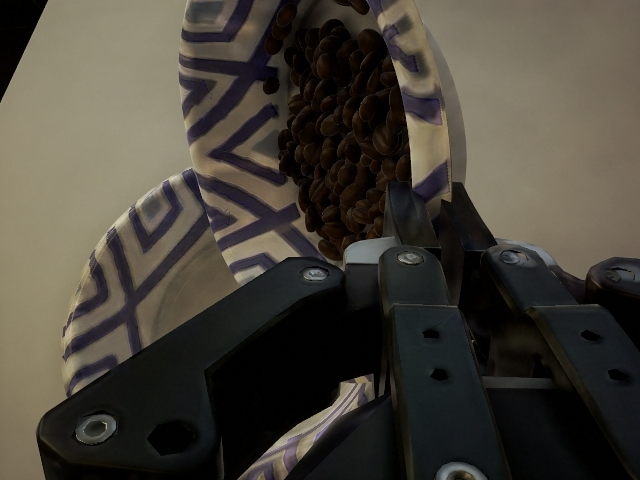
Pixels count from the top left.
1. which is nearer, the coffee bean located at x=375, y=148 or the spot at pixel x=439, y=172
the spot at pixel x=439, y=172
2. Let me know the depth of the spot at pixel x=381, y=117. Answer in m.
It's 0.211 m away.
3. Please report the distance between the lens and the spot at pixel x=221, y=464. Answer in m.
That's 0.086 m.
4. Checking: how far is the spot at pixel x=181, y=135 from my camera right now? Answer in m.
Maybe 0.361 m.
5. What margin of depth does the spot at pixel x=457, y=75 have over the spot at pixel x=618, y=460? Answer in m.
The spot at pixel x=457, y=75 sits 0.258 m further back.
